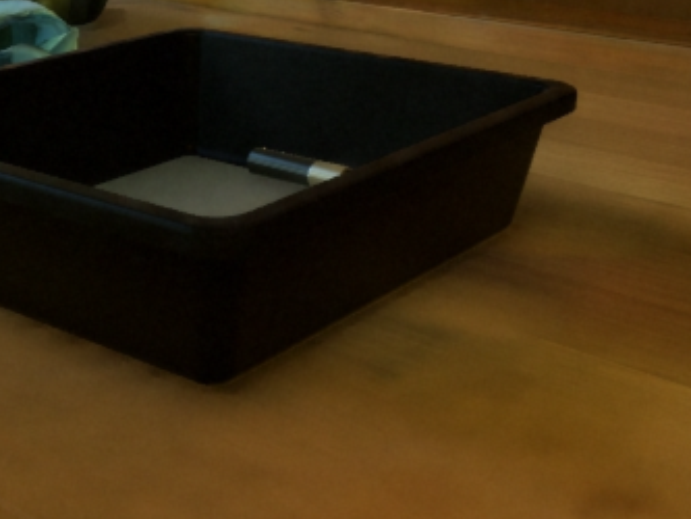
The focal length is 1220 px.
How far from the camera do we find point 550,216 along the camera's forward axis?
16.62 inches

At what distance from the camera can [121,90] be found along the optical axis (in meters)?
0.450

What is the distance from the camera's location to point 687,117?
0.547 meters

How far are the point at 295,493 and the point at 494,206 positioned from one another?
153 millimetres

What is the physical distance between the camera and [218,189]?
43.6cm

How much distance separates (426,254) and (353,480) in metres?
0.108

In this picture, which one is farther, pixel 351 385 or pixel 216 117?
pixel 216 117

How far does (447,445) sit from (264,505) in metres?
0.047

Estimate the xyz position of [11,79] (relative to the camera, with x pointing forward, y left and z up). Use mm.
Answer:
(409, 114, 61)

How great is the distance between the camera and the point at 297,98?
17.65 inches

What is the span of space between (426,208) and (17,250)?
0.113m

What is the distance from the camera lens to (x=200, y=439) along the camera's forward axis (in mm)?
278

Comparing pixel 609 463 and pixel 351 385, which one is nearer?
pixel 609 463

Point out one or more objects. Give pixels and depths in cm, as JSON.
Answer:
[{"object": "black tray", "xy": [50, 189], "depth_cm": 29.0}]

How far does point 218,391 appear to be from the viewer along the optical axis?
0.983ft

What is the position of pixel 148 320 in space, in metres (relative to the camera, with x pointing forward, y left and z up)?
(0.298, 0.048, -0.015)

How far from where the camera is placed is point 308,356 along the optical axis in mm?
319

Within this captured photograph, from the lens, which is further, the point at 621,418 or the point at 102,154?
the point at 102,154
